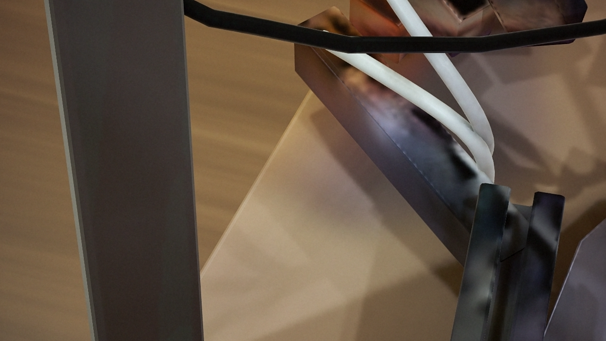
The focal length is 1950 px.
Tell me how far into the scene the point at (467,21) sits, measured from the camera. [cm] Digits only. 60.3
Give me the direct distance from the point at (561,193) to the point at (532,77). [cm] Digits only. 4.9
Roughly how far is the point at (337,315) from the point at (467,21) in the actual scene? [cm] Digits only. 10.0
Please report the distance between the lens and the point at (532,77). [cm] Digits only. 64.5
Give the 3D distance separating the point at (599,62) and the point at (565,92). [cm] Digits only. 1.8
